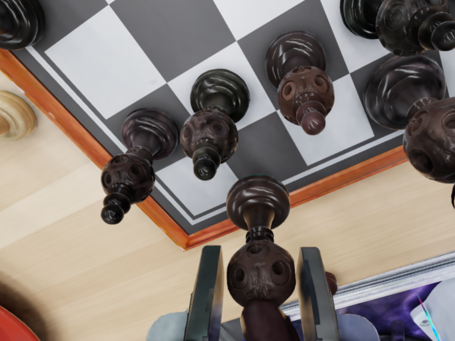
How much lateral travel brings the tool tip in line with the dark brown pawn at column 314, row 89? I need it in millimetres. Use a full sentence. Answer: Compared with the fingertips, the dark brown pawn at column 314, row 89 sits off to the side by 18 mm right.
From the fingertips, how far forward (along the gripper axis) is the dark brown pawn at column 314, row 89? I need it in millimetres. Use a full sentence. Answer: Ignoring sideways offset, the dark brown pawn at column 314, row 89 is ahead of the fingertips along the gripper's axis by 20 mm.
